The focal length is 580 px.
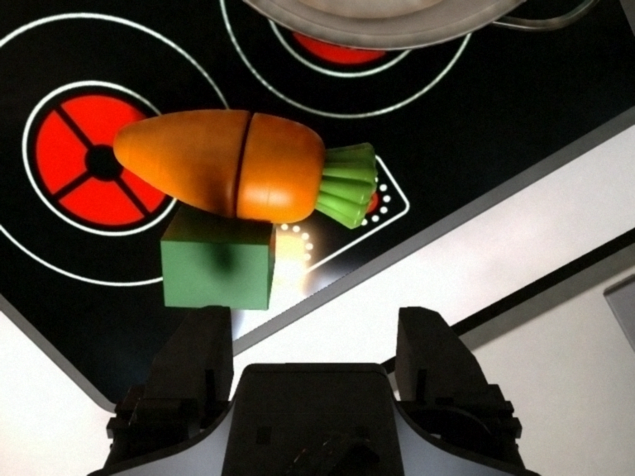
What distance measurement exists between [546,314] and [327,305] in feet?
0.693

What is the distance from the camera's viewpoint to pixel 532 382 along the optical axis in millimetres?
420

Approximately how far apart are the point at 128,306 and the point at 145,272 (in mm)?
19

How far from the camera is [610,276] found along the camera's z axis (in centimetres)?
38.8

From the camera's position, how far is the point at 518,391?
42.3 cm

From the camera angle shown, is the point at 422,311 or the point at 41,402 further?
the point at 41,402

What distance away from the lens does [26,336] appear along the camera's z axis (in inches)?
10.23

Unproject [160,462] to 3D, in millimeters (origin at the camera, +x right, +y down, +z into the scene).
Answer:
(-32, 46, 119)

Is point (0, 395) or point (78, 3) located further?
point (0, 395)

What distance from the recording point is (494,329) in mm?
414

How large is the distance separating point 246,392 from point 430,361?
60 mm

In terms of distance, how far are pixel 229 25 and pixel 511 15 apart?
0.098m

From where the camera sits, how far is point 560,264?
0.807ft

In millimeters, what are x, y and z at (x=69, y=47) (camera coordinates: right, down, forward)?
(-88, -68, 206)

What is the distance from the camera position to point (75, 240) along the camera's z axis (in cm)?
23.6

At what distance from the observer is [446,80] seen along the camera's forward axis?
0.692 ft

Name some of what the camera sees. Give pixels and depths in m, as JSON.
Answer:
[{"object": "toy carrot", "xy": [202, 145], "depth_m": 0.186}]
